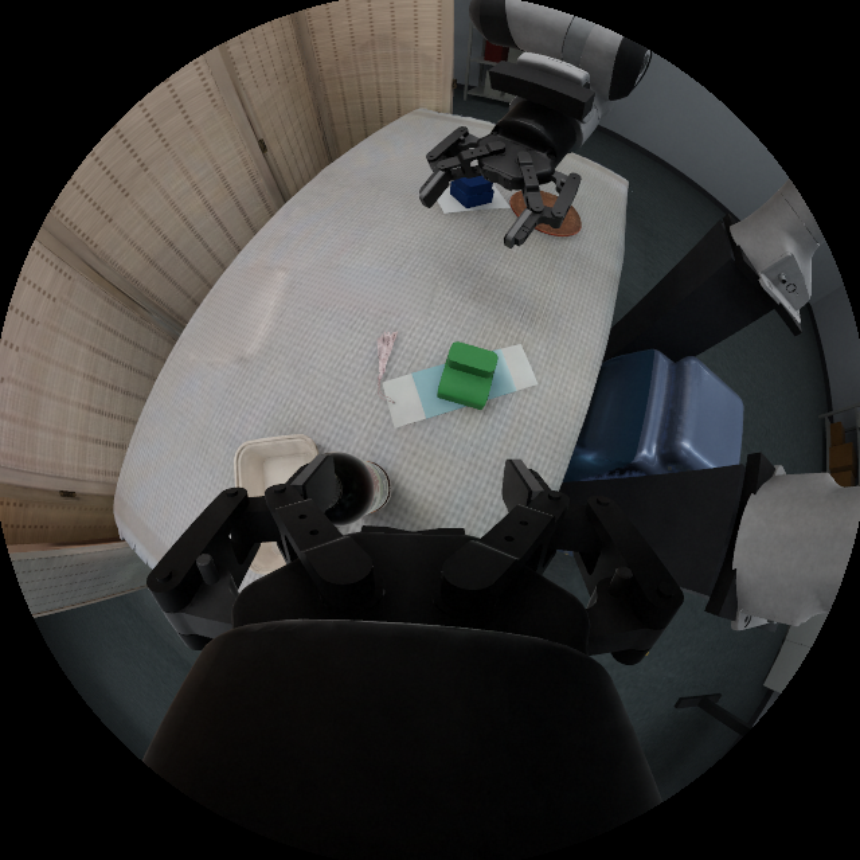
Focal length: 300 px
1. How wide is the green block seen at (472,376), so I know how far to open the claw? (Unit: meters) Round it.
0.06 m
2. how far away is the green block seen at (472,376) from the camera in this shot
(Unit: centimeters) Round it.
38 cm
